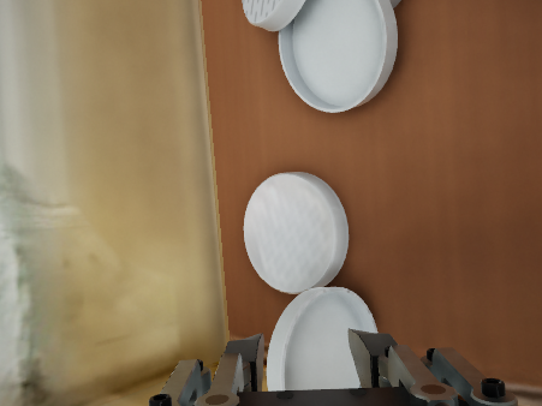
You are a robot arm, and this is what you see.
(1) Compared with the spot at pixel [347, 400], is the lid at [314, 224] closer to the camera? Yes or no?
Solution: no
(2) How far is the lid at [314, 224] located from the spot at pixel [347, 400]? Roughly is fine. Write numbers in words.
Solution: twenty-one centimetres
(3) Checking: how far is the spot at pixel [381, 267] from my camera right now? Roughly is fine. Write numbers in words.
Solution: thirty-two centimetres
